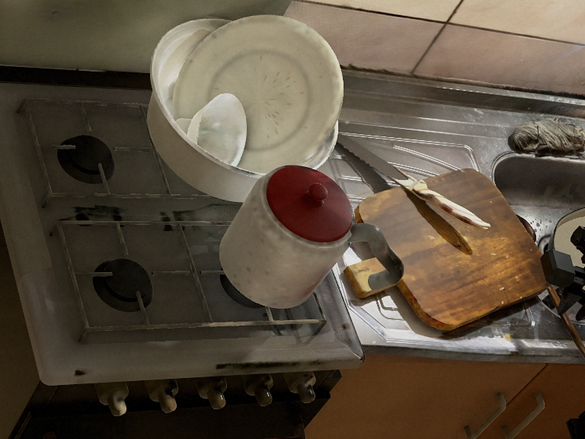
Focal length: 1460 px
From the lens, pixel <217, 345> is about 2.00 m away.
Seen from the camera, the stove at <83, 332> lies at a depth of 1.89 m.
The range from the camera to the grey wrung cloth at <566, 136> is 2.59 m.
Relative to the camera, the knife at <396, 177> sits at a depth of 2.35 m.
